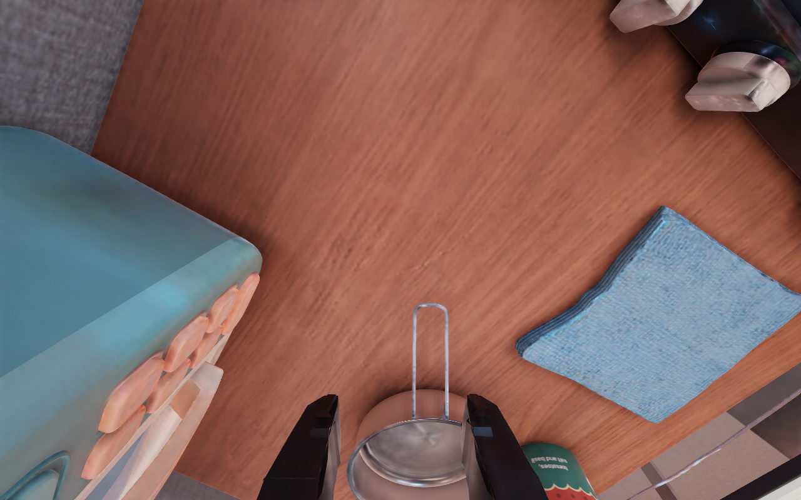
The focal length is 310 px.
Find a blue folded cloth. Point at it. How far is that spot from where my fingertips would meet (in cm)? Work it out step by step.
Where the fingertips would meet: pixel (401, 415), depth: about 12.2 cm
Blue folded cloth: pixel (651, 339), depth: about 17.7 cm
Ahead = object depth - fingertip depth = 17.7 - 12.2 = 5.5 cm
Right of the fingertips: about 14.1 cm
Down from the fingertips: about -1.4 cm
Straight-line distance = sqrt(ahead^2 + right^2 + down^2) = sqrt(5.5^2 + 14.1^2 + (-1.4)^2) = 15.2 cm
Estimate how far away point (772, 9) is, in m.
0.098
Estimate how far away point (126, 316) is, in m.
0.081
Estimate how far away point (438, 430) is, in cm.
21.6
